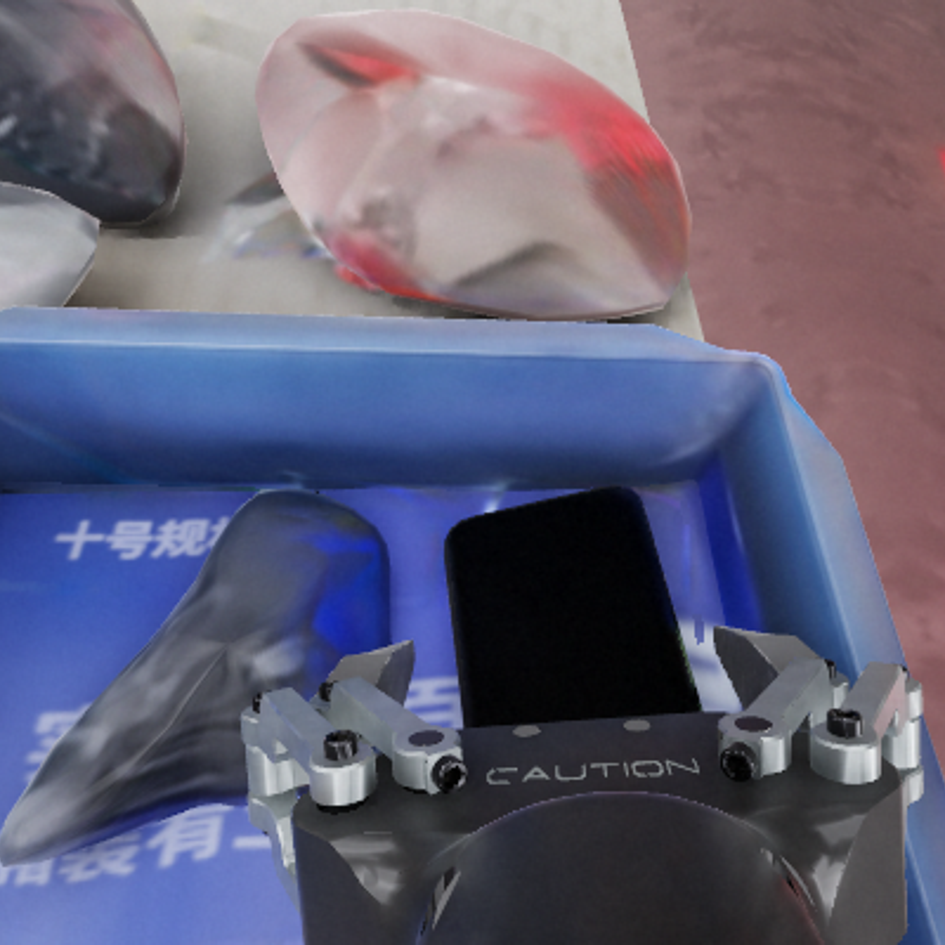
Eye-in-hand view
- Homework: in the wrist camera image, how far above or below the gripper axis is the point at column 457, row 516, in m? Reply in plain English.
- Viewed through the wrist-mounted camera, the point at column 457, row 516 is displaced vertically from the gripper's boresight by 0.03 m up.
- In the hand cam, gripper up or down to aim squarely at the point at column 388, row 27? Reply in plain English.
- For the fingers to point right at the point at column 388, row 27, the wrist-cam view says move up.
- How much should the claw move across and up or down to aim at the point at column 648, row 409, in m? Reply in plain English.
- Getting the TCP in line with the point at column 648, row 409 takes 0.03 m right and 0.07 m up.
- If you want to line up with the point at column 457, row 516, is it a left or a right move? Reply in plain English.
- The point at column 457, row 516 is positioned to the gripper's left.
- Right or left: which way to slide the gripper toward the point at column 388, row 27? Reply in plain English.
- The side of the gripper that the point at column 388, row 27 is on is the left.
- how much further forward from the jaw tips to the point at column 457, row 516
Measure in m. Reply in plain English.
- Counting only the direction the gripper points, the point at column 457, row 516 is ahead of the jaw tips by 0.06 m.
